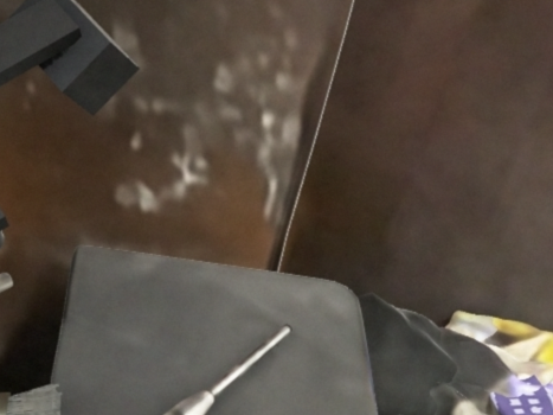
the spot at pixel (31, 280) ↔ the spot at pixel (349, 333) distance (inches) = 8.6
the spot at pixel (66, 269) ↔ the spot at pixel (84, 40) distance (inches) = 13.8
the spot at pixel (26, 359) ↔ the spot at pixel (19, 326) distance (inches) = 1.3
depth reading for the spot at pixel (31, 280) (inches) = 28.0
